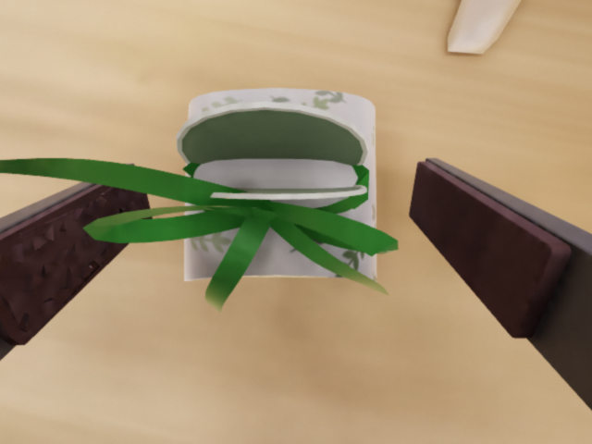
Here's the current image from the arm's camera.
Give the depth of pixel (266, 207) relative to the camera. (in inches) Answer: 2.7 inches
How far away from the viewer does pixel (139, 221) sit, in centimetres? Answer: 6.5 centimetres
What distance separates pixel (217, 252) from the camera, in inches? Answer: 3.1 inches
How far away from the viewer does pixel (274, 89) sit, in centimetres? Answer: 8.1 centimetres
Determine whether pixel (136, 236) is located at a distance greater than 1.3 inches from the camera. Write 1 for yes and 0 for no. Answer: 1
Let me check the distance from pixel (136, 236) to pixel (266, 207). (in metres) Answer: 0.030 metres
